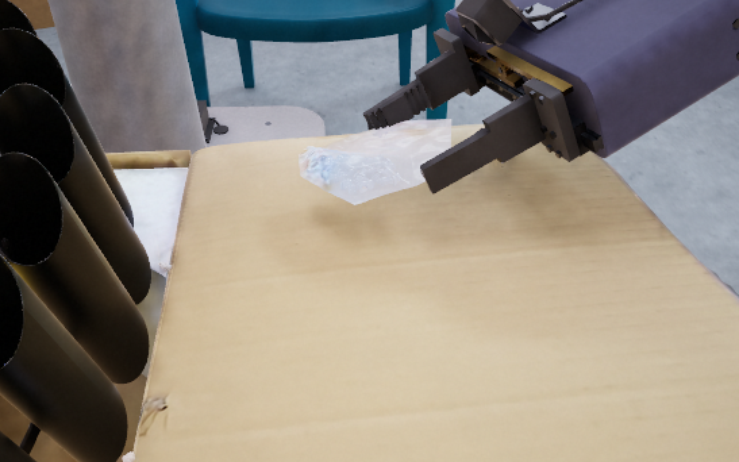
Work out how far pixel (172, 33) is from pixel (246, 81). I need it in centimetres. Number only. 105
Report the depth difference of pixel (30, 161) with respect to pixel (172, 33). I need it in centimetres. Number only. -73
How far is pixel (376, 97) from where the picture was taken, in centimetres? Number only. 204
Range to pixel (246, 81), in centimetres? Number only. 205
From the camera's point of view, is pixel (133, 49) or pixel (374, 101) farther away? pixel (374, 101)
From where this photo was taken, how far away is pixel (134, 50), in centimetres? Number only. 98
